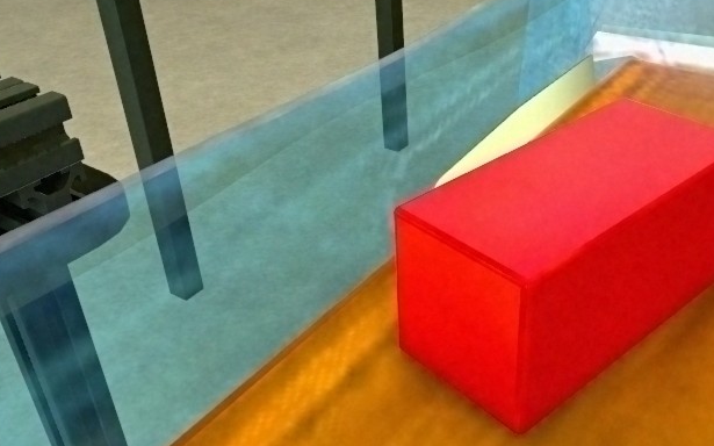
Q: What is the distance between the camera and the long red block near (606, 225)? (in centimetres) No need to be exact. Don't use digits.
A: Eleven centimetres.
Q: What is the distance between the camera and the point at (48, 110)? (in centimetres) No need to be exact. Don't use digits.
A: Twenty-two centimetres.
Q: What is the distance between the camera and the point at (651, 430)? (in centimetres) No need to be exact. Don't use digits.
A: Twelve centimetres.
Q: What is the distance between the camera and the point at (582, 338)? (in centimetres) No need to be exact. Don't use digits.
A: Twelve centimetres.
Q: What is the distance between the camera and the point at (552, 229)? (in centimetres) No need to be exact. Don't use digits.
A: Eleven centimetres.
Q: What is the distance between the camera and the point at (425, 264)? (in centimetres) No need to be exact. Don't use digits.
A: Twelve centimetres.
Q: Where along the depth axis is the point at (62, 142), counting from the camera? (in centimetres) No need to be exact. Don't use digits.
A: Twenty-three centimetres.
